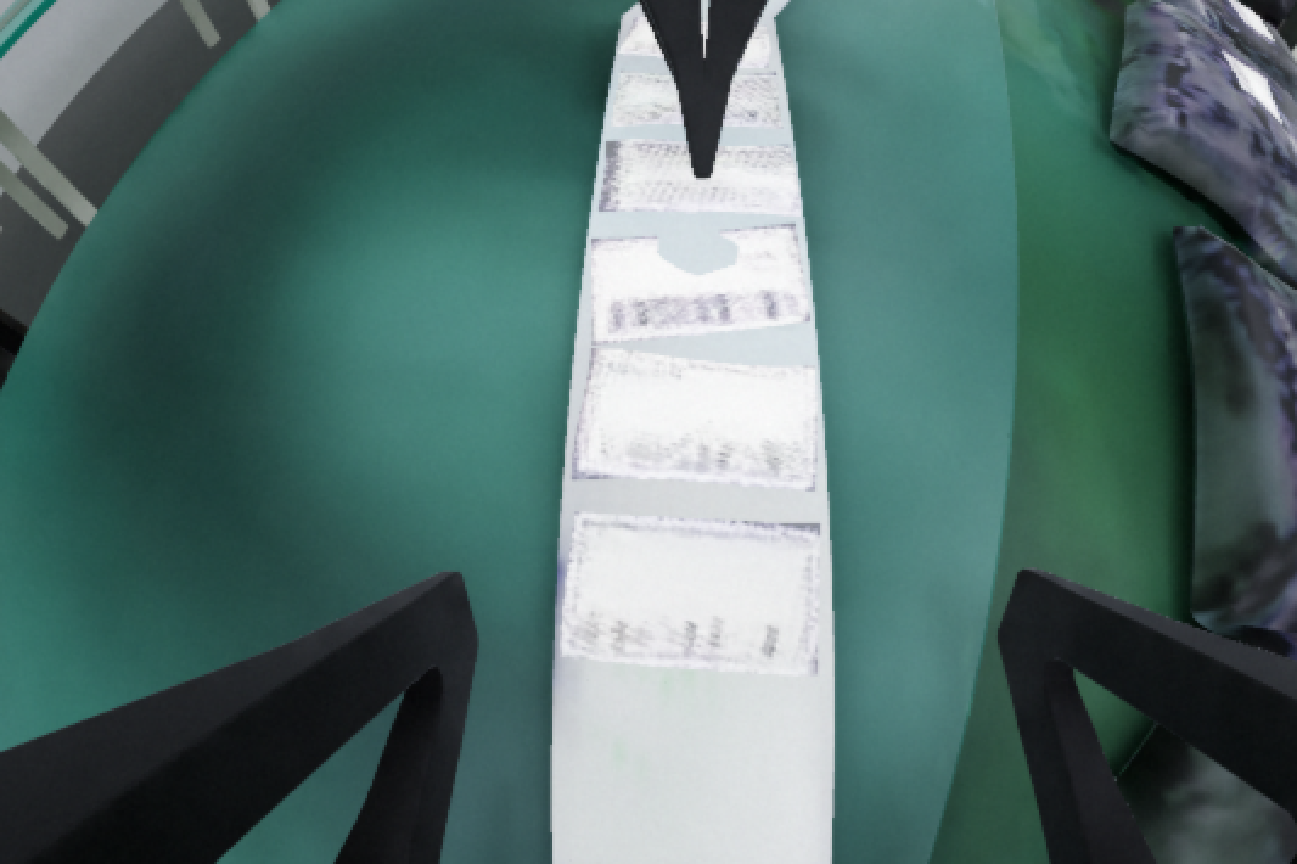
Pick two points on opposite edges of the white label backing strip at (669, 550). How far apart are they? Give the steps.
Real size ~ 6.2 cm
Edge pixels: (559, 550), (829, 550)
Apparent size = 829 - 559 = 270 px
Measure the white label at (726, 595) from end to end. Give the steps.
Real size ~ 5.6 cm
Edge pixels: (564, 587), (817, 600)
Apparent size = sqrt((817 - 564)**2 + (600 - 587)**2) = 253 px
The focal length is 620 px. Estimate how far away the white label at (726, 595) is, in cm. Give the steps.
Distance from the camera = focal length * real size / apparent size = 620 * 5.6 / 253 = 13.7 cm
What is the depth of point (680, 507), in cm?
14.1
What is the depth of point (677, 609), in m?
0.133
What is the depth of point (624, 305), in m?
0.152
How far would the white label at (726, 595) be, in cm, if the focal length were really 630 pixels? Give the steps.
Distance from the camera = focal length * real size / apparent size = 630 * 5.6 / 253 = 13.9 cm
